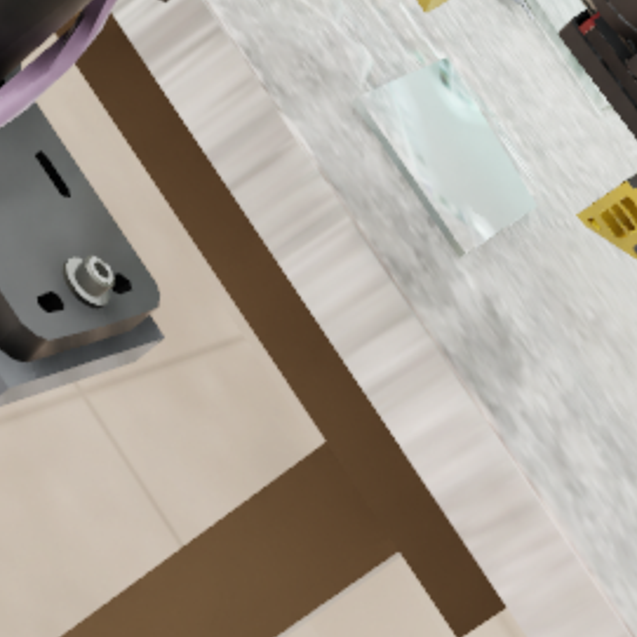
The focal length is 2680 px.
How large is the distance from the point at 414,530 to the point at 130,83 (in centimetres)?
19.2

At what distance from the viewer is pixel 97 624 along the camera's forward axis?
107.3 cm

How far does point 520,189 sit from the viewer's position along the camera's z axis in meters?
0.975

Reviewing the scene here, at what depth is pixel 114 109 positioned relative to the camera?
97.7 cm

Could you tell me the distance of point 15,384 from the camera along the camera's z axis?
0.658 meters

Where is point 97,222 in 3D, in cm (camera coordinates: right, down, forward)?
(-5.9, -2.6, 71.4)

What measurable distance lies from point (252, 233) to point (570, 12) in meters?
0.233

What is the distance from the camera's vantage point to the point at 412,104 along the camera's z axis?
945 mm

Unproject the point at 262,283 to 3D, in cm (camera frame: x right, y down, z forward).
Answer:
(-2.0, -1.3, 96.1)

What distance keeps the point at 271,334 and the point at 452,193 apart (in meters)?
0.088

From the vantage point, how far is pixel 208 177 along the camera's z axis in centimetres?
96.4

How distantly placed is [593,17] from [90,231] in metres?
0.202

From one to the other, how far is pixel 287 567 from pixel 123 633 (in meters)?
0.082

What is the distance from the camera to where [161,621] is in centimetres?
106.0

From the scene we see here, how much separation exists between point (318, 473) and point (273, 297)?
0.298 ft

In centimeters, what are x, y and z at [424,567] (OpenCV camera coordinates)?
(3.8, 8.9, 95.0)

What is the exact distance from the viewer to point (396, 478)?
950 mm

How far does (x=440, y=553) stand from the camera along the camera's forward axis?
94.6 centimetres
